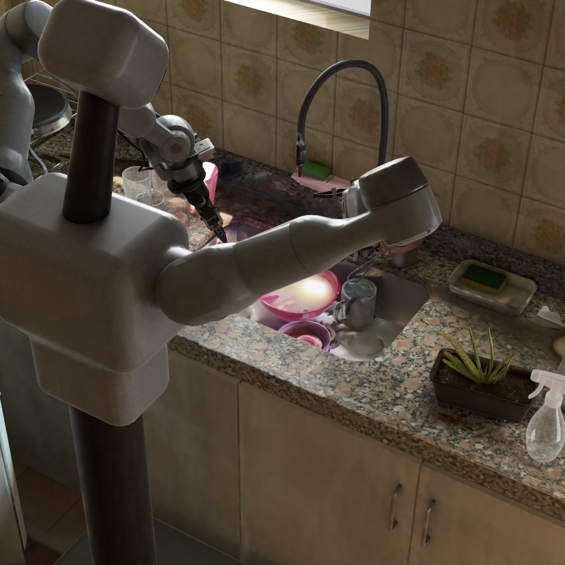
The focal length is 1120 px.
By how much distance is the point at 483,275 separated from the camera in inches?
95.30

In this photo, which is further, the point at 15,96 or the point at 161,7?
the point at 161,7

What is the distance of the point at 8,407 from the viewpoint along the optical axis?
290.7 cm

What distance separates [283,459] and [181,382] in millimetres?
278

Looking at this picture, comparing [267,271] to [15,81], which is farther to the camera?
[15,81]

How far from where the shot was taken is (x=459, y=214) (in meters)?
2.459

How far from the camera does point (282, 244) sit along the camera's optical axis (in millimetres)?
1611

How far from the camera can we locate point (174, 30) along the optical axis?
103.01 inches

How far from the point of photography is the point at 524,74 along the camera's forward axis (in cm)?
219.2

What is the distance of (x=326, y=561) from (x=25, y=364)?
0.879 metres

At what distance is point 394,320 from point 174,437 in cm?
57.3

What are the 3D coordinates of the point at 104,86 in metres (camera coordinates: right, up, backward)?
(-0.246, 0.270, -1.542)

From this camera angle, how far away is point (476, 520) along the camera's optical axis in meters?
2.166

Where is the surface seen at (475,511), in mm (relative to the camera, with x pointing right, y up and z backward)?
(371, -440, -2154)

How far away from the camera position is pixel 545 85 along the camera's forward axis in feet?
7.153

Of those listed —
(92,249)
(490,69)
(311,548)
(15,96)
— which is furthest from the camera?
(311,548)

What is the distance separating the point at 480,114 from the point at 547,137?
0.146 meters

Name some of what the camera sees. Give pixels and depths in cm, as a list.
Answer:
- clear spray bottle [545, 444]: 199.1 cm
- grey mug [363, 304]: 246.7 cm
- sponge tray [511, 305]: 237.9 cm
- dark planter tray [470, 373]: 212.5 cm
